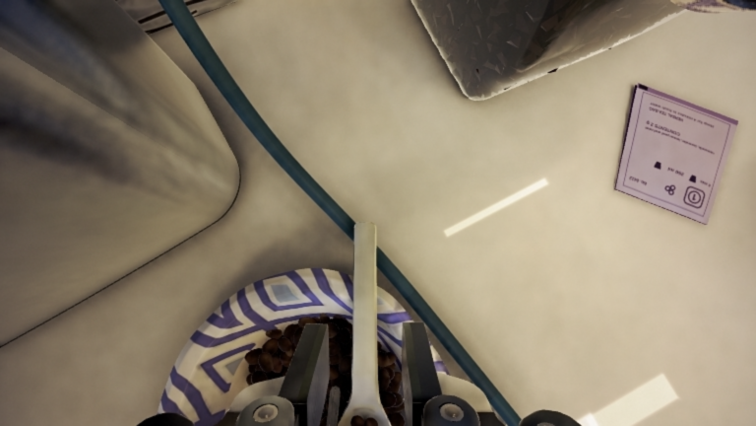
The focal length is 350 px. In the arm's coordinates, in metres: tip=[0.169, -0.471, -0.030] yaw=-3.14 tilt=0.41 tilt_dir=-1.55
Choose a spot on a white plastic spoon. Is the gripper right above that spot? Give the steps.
White plastic spoon: at (365, 371)
Spot straight below the gripper: (370, 325)
Gap right in the picture: about -0.003 m
Gap up in the picture: about -0.023 m
Picture right, in the arm's axes = (cos(yaw), sin(yaw)) = (cos(-3.14), sin(-3.14)) = (-1.000, -0.002)
Picture up, in the arm's axes = (-sin(yaw), cos(yaw)) = (0.002, -1.000)
Move = gap right * picture right + gap up * picture up = -0.003 * (-1.000, -0.002) + (-0.023) * (0.002, -1.000) = (0.003, 0.023) m
Target = tip + move = (0.169, -0.471) + (0.003, 0.023) = (0.172, -0.448) m
Length of the move = sqrt(0.003^2 + 0.023^2) = 0.023 m
Lined up (within 0.02 m)? 0.023 >= 0.02, so no
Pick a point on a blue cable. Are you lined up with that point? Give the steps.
Blue cable: at (203, 44)
Spot straight below the gripper: (370, 325)
Gap right in the picture: about -0.065 m
Gap up in the picture: about 0.113 m
Picture right, in the arm's axes = (cos(yaw), sin(yaw)) = (cos(-3.14), sin(-3.14)) = (-1.000, -0.002)
Picture up, in the arm's axes = (-sin(yaw), cos(yaw)) = (0.002, -1.000)
Move = gap right * picture right + gap up * picture up = -0.065 * (-1.000, -0.002) + 0.113 * (0.002, -1.000) = (0.065, -0.113) m
Target = tip + move = (0.169, -0.471) + (0.065, -0.113) = (0.234, -0.584) m
Length of the move = sqrt(0.065^2 + (-0.113)^2) = 0.130 m
Lined up (within 0.02 m)? 0.130 >= 0.02, so no
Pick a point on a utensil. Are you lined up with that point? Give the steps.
Utensil: at (332, 411)
Spot straight below the gripper: (370, 325)
Gap right in the picture: about -0.021 m
Gap up in the picture: about -0.047 m
Picture right, in the arm's axes = (cos(yaw), sin(yaw)) = (cos(-3.14), sin(-3.14)) = (-1.000, -0.002)
Picture up, in the arm's axes = (-sin(yaw), cos(yaw)) = (0.002, -1.000)
Move = gap right * picture right + gap up * picture up = -0.021 * (-1.000, -0.002) + (-0.047) * (0.002, -1.000) = (0.021, 0.047) m
Target = tip + move = (0.169, -0.471) + (0.021, 0.047) = (0.190, -0.424) m
Length of the move = sqrt(0.021^2 + 0.047^2) = 0.051 m
Lined up (within 0.02 m)? 0.051 >= 0.02, so no
